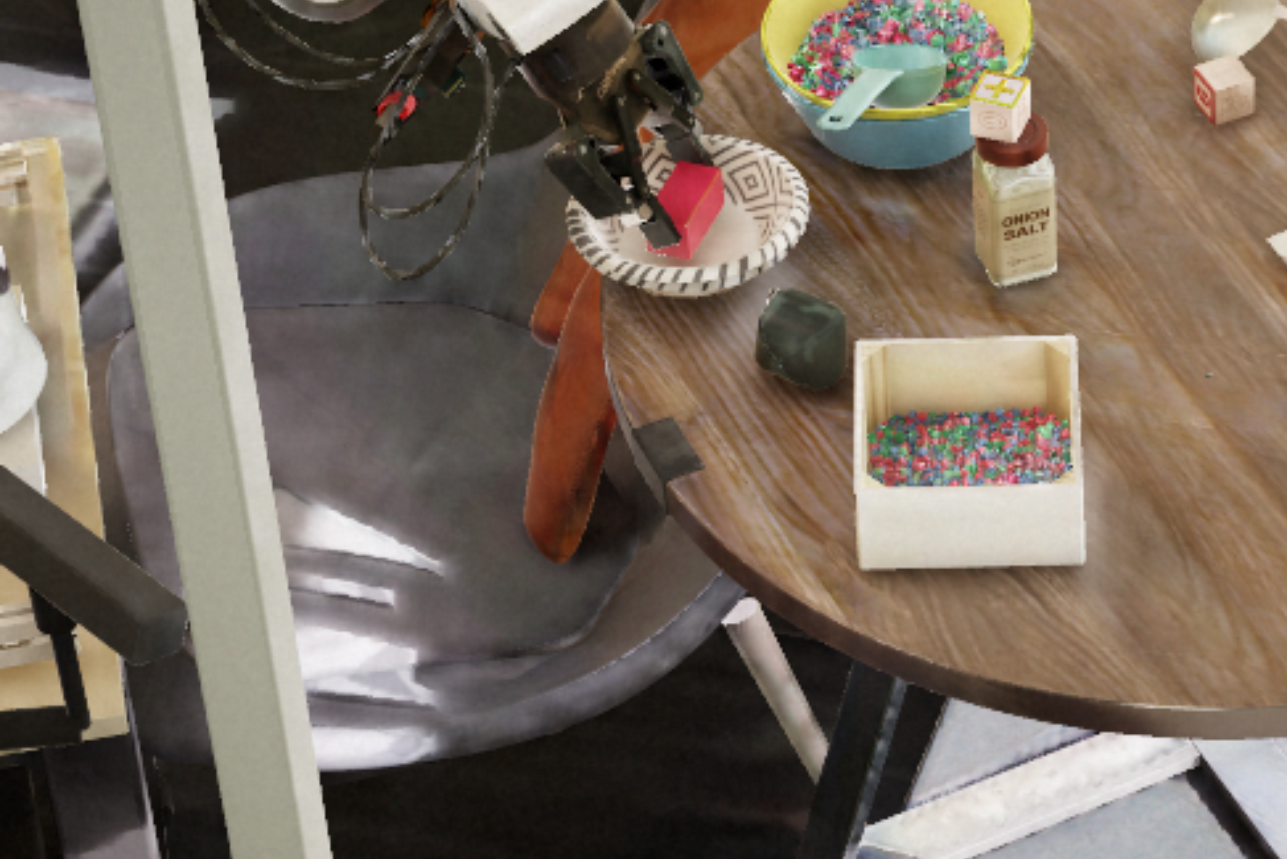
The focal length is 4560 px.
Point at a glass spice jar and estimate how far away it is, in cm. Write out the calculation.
Position in the image: (1026, 255)
Endpoints: (975, 218), (1056, 218)
Size in the image = 1056 − 975 = 81 px
True size ≈ 5.1 cm
Distance from the camera = focal length × true size ÷ size in the image = 4560 × 5.1 ÷ 81 = 287.1 cm
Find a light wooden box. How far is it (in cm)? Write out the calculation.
Position in the image: (897, 535)
Endpoints: (853, 455), (1080, 449)
Size in the image = √((1080 − 853)² + (455 − 449)²) = 227 px
True size ≈ 13.1 cm
Distance from the camera = focal length × true size ÷ size in the image = 4560 × 13.1 ÷ 227 = 263.2 cm
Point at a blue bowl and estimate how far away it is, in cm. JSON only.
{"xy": [936, 138], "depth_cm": 289.8}
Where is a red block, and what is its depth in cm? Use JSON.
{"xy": [685, 186], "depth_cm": 286.4}
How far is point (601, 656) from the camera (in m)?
3.490
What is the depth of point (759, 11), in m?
3.555
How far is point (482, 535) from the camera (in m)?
3.657
